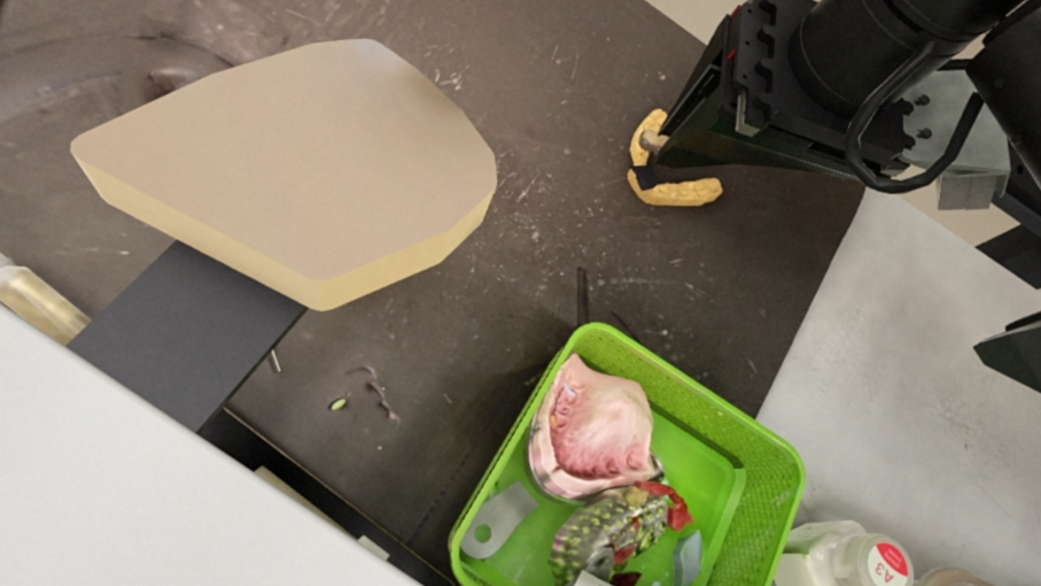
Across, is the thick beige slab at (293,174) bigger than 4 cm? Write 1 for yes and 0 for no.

1

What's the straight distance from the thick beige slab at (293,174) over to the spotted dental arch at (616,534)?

20.8 cm

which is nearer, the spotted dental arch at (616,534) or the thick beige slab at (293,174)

the thick beige slab

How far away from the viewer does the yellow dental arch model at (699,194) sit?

43.4 cm

